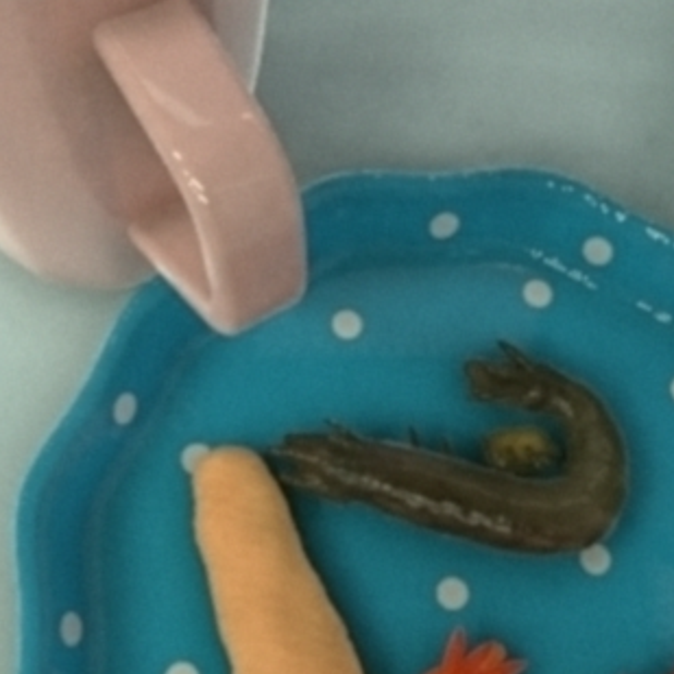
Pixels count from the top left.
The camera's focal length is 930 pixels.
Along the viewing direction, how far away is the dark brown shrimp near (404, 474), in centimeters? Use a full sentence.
In this image, the depth of the dark brown shrimp near (404, 474) is roughly 20 cm.
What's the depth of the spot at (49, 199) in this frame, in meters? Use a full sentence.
The camera is separated from the spot at (49, 199) by 0.18 m.
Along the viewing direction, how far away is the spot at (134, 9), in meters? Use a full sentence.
The estimated depth of the spot at (134, 9) from the camera is 0.14 m.
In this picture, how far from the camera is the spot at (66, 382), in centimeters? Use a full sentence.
From the lens, the spot at (66, 382) is about 22 cm away.
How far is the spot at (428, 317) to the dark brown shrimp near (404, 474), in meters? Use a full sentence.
The spot at (428, 317) and the dark brown shrimp near (404, 474) are 0.05 m apart.
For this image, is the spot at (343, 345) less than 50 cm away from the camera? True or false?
True.
